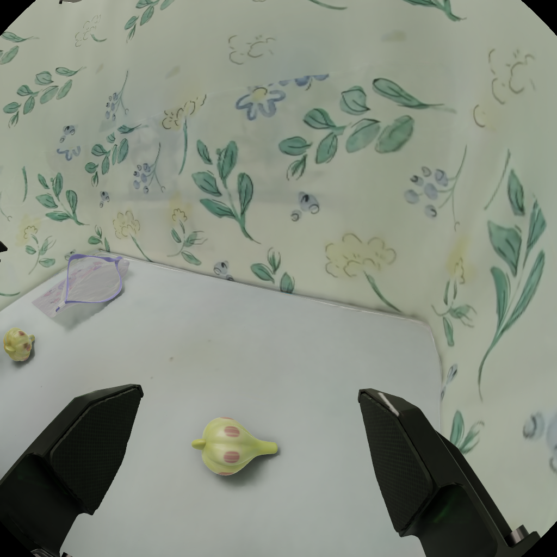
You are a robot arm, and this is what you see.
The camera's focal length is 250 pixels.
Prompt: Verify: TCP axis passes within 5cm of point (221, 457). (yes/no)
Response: no

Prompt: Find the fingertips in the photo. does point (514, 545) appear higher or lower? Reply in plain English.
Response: Point (514, 545) is lower in the photo.

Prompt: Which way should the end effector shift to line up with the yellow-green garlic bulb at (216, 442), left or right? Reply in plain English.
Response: The side of the gripper that the yellow-green garlic bulb at (216, 442) is on is the left.

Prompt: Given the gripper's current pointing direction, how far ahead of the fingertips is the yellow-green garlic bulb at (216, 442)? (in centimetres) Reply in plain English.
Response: Depth-wise, along the approach, the yellow-green garlic bulb at (216, 442) lies in front of the fingers by 8.0cm.

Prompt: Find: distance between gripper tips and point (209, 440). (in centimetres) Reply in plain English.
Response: The gap from the gripper tips to point (209, 440) is around 15.5cm.

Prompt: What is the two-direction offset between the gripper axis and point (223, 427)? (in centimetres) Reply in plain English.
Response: The in-plane displacement from the gripper axis to point (223, 427) amounts to 3.8cm left and 11.2cm down.

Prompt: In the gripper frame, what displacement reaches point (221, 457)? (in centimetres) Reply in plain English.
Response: The TCP reaches point (221, 457) after a tool-frame translation of 3.8cm left, 12.7cm down and 6.9cm forward.

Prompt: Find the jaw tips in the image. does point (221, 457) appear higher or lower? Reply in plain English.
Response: Point (221, 457) is lower in the image.

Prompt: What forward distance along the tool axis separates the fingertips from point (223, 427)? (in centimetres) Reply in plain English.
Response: The fingertips would draw even with point (223, 427) after a forward move of 9.4cm.

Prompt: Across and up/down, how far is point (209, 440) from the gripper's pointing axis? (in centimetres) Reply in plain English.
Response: The sideways and vertical offset from the gripper's axis to point (209, 440) is 5.1cm left and 12.1cm down.

